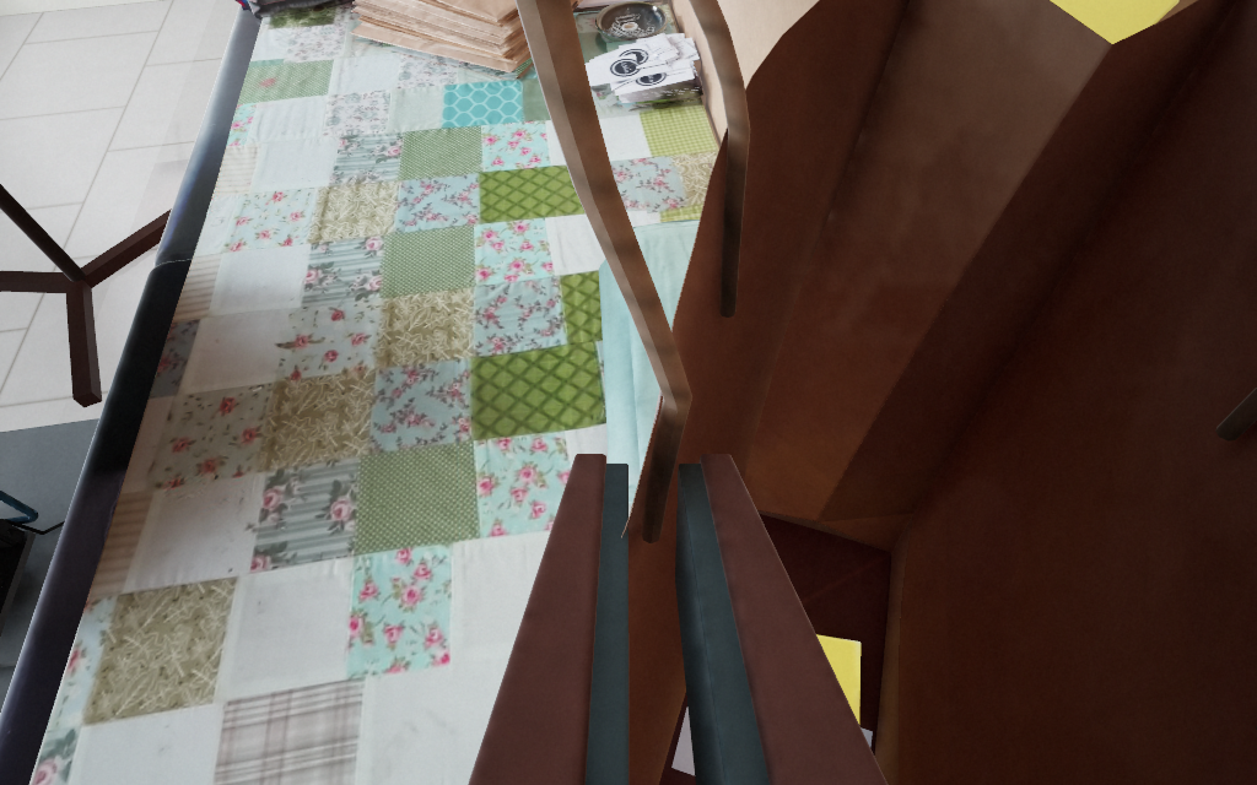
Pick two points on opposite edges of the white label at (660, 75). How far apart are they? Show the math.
True span: about 9.4 cm
Edges: (611, 86), (692, 68)
Apparent span = sqrt((692 - 611)^2 + (86 - 68)^2) = 83 px
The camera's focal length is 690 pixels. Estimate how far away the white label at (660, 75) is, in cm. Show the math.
Distance = focal length * true span / apparent span = 690 * 9.4 / 83 = 78.1 cm
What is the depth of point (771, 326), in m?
0.213
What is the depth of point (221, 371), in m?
0.597
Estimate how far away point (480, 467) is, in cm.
53.7
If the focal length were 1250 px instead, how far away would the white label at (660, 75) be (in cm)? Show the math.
Distance = focal length * true span / apparent span = 1250 * 9.4 / 83 = 141.6 cm
